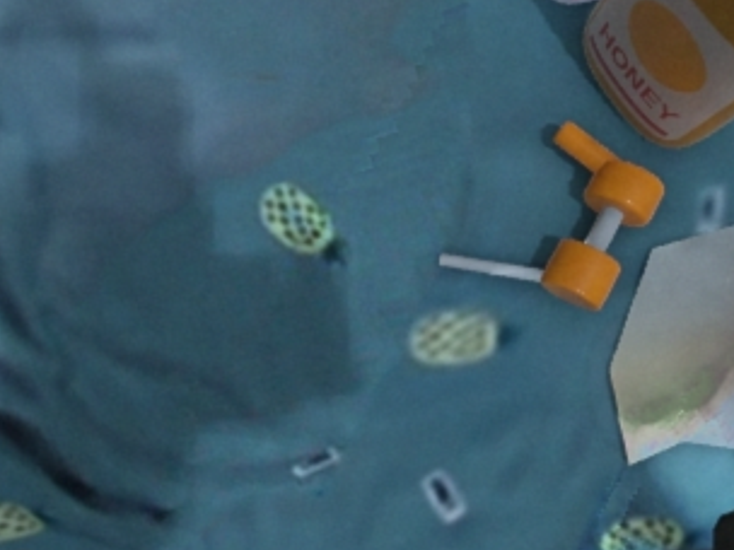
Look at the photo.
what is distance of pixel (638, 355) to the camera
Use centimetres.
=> It's roughly 34.2 cm from the lens.
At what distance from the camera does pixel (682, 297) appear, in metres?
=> Approximately 0.345 m.
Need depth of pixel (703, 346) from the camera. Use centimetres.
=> It's about 34.2 cm away.
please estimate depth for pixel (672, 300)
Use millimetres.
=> Pixel (672, 300) sits about 345 mm away.
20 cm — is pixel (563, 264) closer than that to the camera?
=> no
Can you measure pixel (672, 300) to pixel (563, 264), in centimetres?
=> Looks like 6.4 cm.
